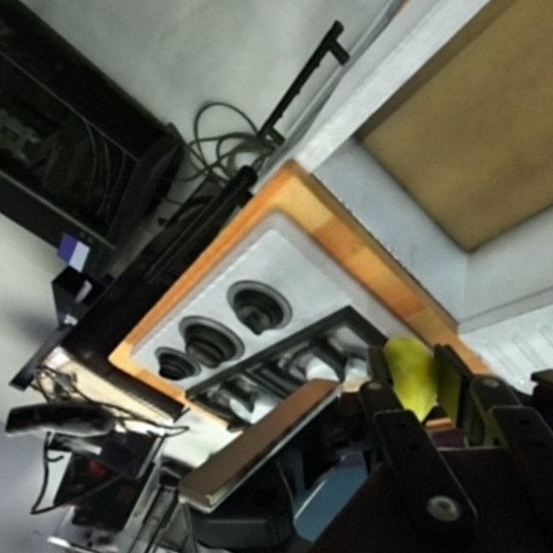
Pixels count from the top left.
I need the actual distance from pixel (427, 66) to the stove knob near (257, 308), not the on-screen one.
Answer: 177 millimetres
camera to pixel (189, 140) distance pls
Answer: 934 millimetres
What's the as-the-crow-flies distance from pixel (366, 13) to pixel (286, 8)?
Answer: 134 millimetres
